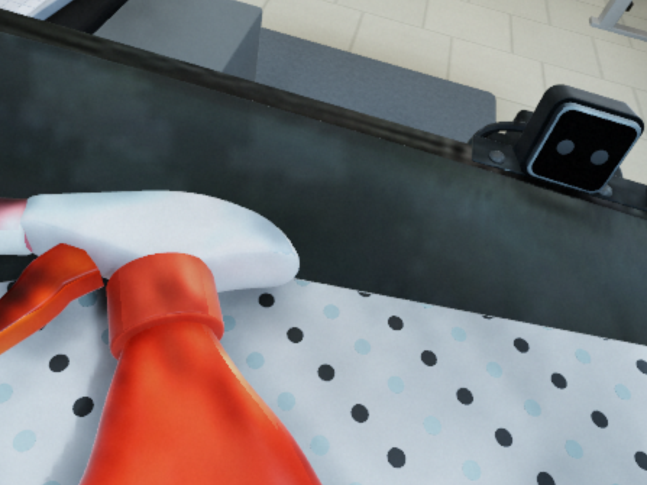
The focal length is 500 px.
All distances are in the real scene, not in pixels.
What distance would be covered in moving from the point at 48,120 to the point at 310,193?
13.7 centimetres

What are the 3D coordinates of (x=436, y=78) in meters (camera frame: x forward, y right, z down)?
(1.683, 0.376, -0.554)

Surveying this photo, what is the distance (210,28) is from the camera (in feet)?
2.481

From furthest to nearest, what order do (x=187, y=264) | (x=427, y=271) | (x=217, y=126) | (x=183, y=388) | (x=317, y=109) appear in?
(x=317, y=109)
(x=217, y=126)
(x=427, y=271)
(x=187, y=264)
(x=183, y=388)

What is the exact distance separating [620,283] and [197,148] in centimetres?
21.9

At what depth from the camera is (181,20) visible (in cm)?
75.4

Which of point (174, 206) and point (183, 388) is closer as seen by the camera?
point (183, 388)

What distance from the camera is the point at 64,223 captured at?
148mm

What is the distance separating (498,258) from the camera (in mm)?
249

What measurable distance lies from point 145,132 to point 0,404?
0.151 m

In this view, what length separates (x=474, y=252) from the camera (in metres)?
0.248

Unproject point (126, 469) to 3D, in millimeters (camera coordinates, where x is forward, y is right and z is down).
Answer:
(109, -42, 48)

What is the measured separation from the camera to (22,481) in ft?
0.434

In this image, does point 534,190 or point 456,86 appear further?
point 456,86

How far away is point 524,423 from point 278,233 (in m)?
0.100

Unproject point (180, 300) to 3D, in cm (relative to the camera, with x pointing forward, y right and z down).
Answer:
(13.5, -3.9, 1.5)

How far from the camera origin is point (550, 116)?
0.259 meters

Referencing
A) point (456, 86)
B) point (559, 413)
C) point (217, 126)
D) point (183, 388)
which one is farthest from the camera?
point (456, 86)

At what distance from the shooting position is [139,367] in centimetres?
12.7

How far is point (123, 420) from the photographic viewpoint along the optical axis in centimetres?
11.8

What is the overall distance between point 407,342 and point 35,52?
0.257m

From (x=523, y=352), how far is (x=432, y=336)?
0.110 feet

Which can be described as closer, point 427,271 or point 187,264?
point 187,264
